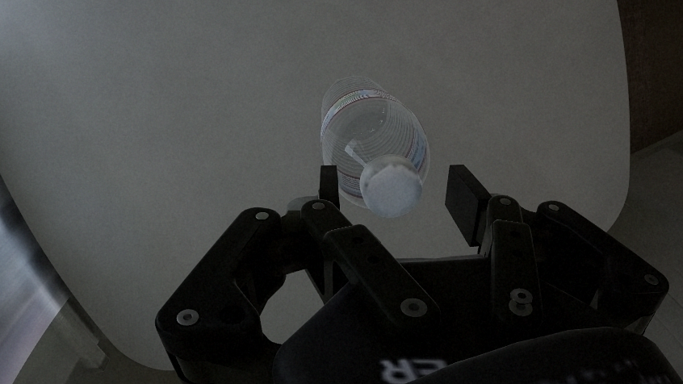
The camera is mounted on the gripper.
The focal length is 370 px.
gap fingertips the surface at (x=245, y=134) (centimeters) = 21.6
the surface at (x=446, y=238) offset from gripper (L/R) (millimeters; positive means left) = -105
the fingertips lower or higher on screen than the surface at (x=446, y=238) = higher
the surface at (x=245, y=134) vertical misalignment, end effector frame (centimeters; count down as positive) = 3.3
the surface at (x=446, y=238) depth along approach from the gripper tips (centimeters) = 18.4
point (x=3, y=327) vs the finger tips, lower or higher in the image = lower
